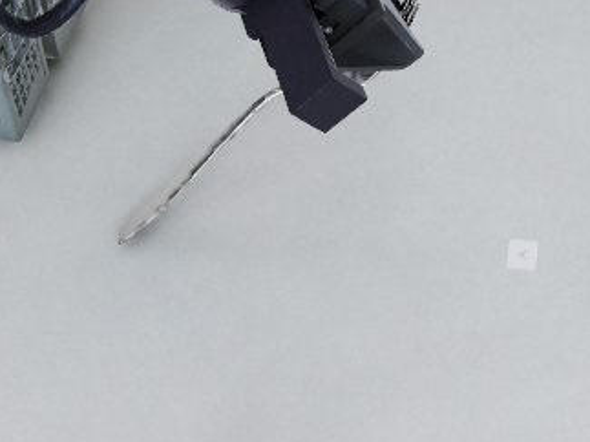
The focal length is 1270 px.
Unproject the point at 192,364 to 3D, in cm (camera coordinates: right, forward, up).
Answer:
(-4.9, 60.6, -6.9)

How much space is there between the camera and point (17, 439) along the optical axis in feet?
1.912

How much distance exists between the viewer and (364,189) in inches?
26.27

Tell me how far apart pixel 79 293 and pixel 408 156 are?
0.188 m

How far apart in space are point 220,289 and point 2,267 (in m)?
0.111

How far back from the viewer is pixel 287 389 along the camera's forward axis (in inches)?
23.50

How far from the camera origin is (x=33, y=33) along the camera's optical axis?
18.55 inches

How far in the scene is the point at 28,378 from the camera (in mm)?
602

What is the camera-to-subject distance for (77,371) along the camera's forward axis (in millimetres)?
604

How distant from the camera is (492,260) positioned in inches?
25.19

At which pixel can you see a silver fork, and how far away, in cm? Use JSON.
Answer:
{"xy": [170, 196], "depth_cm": 62.1}

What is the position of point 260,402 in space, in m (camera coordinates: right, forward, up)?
(-0.016, 0.593, -0.086)

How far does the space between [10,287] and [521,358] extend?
25.4 centimetres

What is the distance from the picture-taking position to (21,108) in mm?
681
